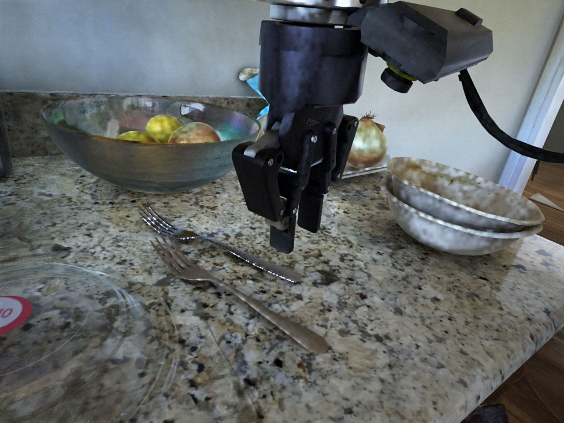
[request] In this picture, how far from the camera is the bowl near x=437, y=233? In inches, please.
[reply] approx. 17.6 inches
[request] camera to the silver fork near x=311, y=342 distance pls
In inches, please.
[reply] approx. 12.0 inches
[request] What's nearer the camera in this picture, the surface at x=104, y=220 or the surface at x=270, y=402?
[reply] the surface at x=270, y=402
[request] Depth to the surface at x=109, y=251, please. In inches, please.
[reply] approx. 15.3 inches
